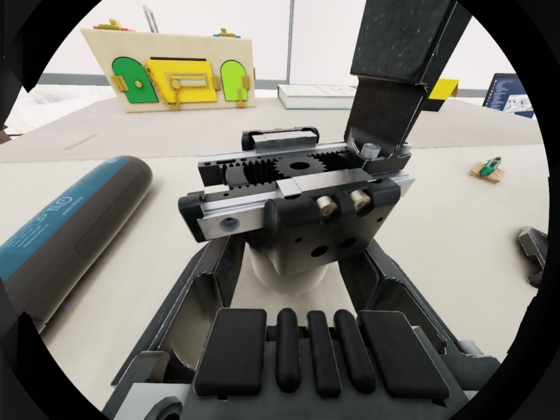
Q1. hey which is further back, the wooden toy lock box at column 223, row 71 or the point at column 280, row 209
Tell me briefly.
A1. The farther one is the wooden toy lock box at column 223, row 71.

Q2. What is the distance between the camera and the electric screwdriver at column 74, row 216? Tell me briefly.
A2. About 0.107 m.

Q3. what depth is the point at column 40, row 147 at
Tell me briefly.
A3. Close to 0.246 m.

